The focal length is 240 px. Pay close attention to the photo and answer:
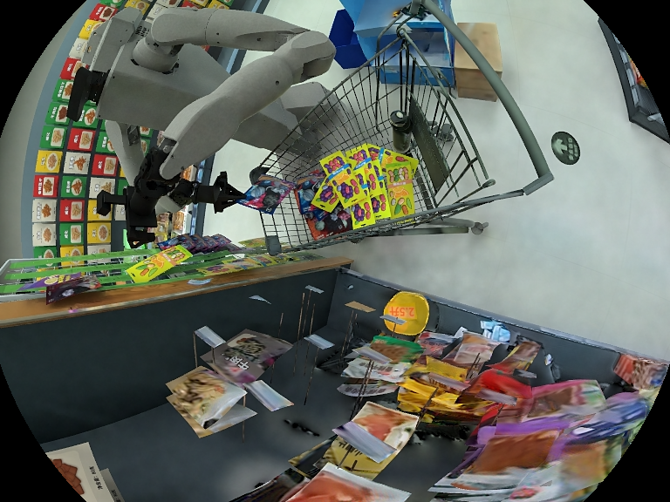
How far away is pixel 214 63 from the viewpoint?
656 millimetres

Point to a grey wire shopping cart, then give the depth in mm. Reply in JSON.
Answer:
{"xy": [419, 121], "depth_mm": 627}

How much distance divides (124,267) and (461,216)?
150.6 centimetres

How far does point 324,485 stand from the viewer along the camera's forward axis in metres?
0.277

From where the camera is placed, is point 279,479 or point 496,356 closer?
point 279,479

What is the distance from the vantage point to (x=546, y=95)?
80.0cm

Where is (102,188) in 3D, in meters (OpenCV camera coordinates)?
(-1.996, -0.536, 1.363)

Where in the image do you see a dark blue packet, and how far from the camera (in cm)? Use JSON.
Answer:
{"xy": [265, 192], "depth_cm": 72.9}

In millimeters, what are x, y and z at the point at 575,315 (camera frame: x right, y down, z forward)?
(1290, 344, 819)

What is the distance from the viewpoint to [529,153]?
29.0 cm

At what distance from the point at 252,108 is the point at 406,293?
0.949 metres

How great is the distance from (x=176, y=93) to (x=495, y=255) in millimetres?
1487

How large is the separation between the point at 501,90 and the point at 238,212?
2.056 m

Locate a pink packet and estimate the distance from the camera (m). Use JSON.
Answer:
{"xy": [564, 395], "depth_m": 0.429}

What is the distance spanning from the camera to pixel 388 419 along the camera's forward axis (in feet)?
1.682

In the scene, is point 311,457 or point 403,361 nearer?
point 311,457

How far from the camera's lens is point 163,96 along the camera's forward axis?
0.482m

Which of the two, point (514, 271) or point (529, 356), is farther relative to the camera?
point (514, 271)

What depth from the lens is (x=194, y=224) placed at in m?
2.184

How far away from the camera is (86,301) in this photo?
1.114 feet
